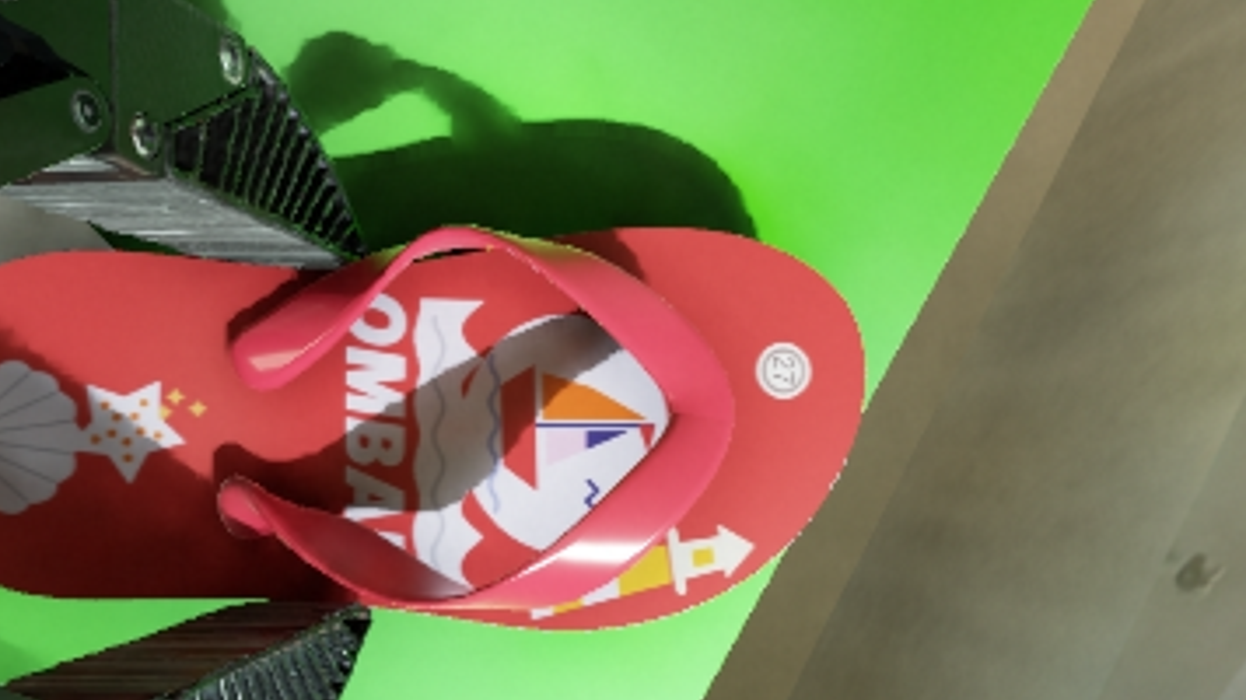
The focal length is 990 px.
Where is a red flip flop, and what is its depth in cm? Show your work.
Position in the image: (516, 379)
Opposite edges: (367, 604), (373, 255)
Span in the image = sqrt((373 - 367)^2 + (604 - 255)^2) = 349 px
Physical span: about 6.0 cm
Distance from the camera = focal length * physical span / span in the image = 990 * 6.0 / 349 = 17.0 cm
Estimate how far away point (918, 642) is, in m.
0.95
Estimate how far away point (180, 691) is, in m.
0.13
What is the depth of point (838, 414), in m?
0.20
